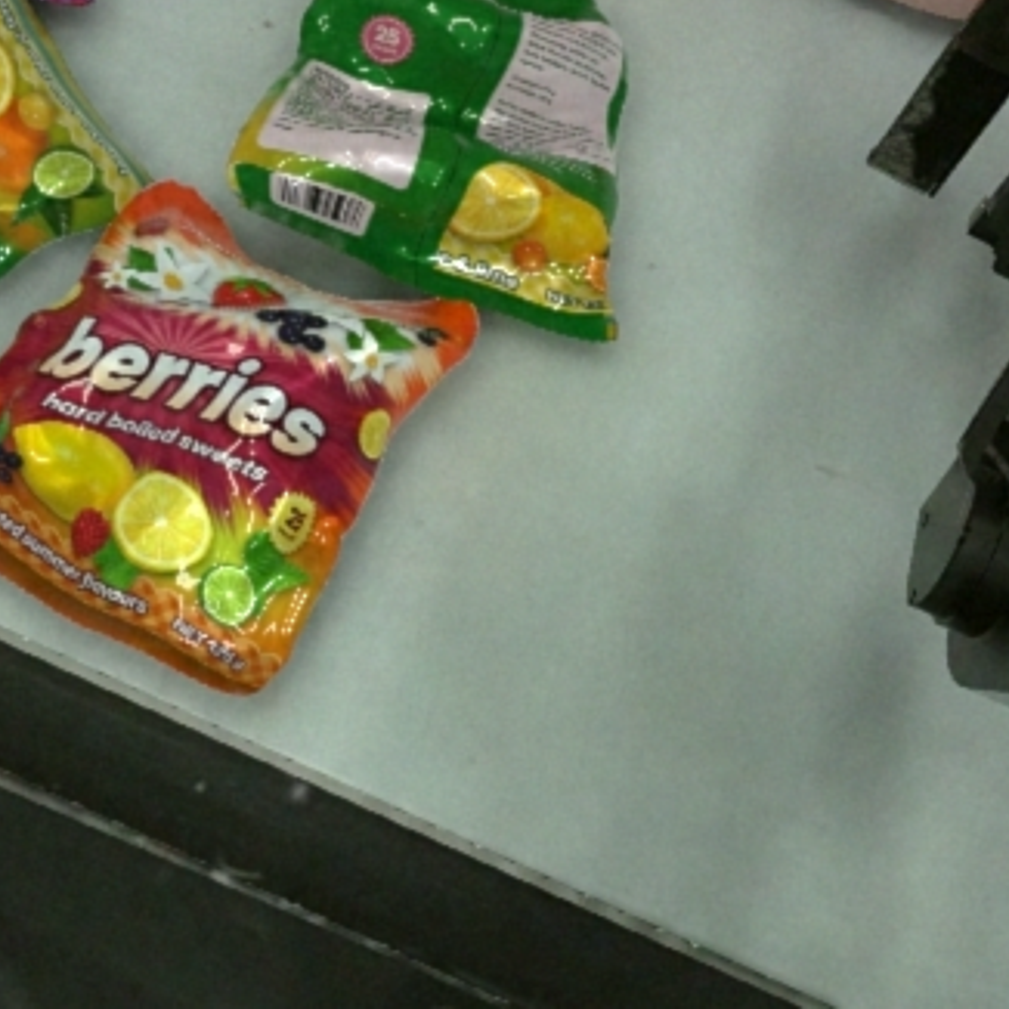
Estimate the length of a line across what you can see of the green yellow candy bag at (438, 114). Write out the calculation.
Actual size ~ 12.3 cm
Endpoints: (285, 68), (618, 170)
Apparent size = sqrt((618 - 285)**2 + (170 - 68)**2) = 348 px
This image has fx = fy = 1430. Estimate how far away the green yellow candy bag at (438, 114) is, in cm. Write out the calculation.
Depth = focal length * actual size / apparent size = 1430 * 12.3 / 348 = 50.5 cm
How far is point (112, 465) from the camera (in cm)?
43.3
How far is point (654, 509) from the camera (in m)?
0.481
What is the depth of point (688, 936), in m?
0.421
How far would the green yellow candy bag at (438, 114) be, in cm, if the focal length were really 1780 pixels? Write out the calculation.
Depth = focal length * actual size / apparent size = 1780 * 12.3 / 348 = 62.9 cm
